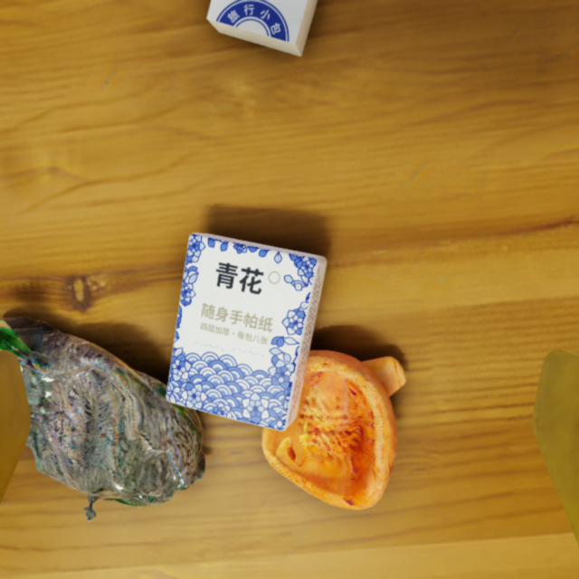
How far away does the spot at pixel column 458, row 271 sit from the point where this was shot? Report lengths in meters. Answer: 0.197
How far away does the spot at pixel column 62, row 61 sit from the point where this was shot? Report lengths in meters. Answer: 0.190
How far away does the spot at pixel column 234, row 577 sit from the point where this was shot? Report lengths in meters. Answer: 0.222
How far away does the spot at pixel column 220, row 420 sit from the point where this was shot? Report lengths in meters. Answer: 0.211
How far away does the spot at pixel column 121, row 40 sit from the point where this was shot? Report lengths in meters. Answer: 0.188
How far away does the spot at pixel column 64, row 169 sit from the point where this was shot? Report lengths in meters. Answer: 0.197
